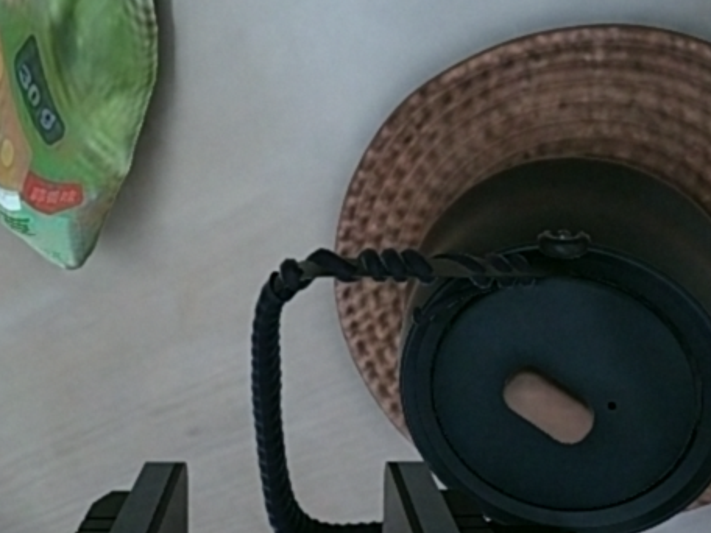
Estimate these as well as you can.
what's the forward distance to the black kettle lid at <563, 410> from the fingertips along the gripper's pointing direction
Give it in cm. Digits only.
5.5
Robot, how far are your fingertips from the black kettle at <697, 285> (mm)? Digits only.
111
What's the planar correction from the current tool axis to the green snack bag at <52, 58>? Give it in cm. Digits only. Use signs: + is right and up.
-7.4, 9.0
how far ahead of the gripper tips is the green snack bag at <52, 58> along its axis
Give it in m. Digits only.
0.145
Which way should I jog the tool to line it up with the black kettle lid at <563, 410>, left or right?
right
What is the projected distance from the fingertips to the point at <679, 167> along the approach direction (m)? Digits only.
0.107
